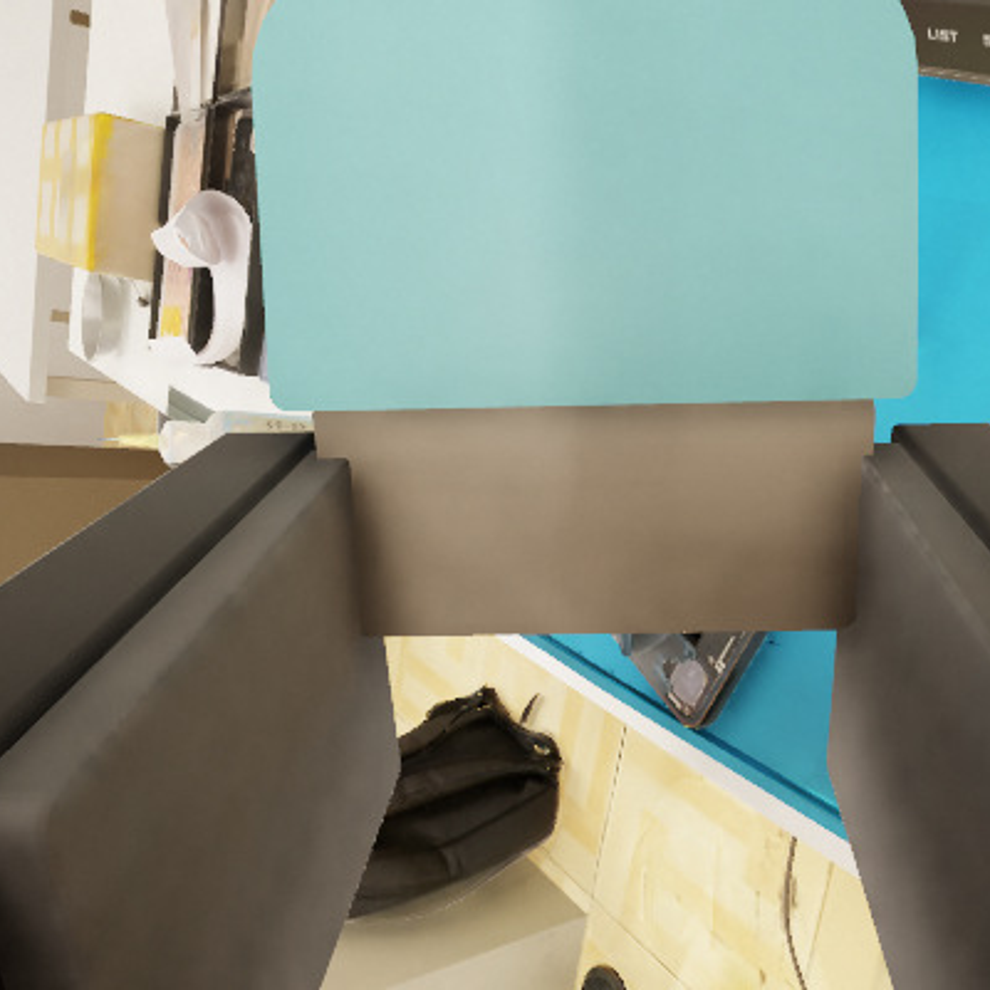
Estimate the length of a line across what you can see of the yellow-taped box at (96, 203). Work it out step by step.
Real size: about 11.6 cm
Edges: (91, 274), (104, 111)
Size in pixels = sqrt((104 - 91)^2 + (274 - 111)^2) = 164 px
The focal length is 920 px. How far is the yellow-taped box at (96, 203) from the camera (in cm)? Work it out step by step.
Distance = focal length * real size / size in pixels = 920 * 11.6 / 164 = 65.1 cm
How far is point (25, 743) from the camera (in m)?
0.032
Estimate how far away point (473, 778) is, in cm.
144.4
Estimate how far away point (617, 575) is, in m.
0.061
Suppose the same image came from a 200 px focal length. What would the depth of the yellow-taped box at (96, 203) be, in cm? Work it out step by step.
Distance = focal length * real size / size in pixels = 200 * 11.6 / 164 = 14.1 cm
